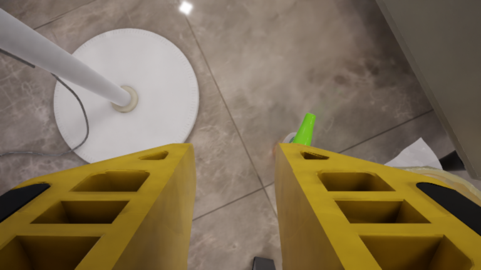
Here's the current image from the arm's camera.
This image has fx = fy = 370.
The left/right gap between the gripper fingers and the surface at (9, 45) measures 258 mm left.
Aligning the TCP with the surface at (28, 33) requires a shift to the left.
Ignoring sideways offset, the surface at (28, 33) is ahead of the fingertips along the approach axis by 348 mm.
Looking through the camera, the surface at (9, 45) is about 415 mm away.
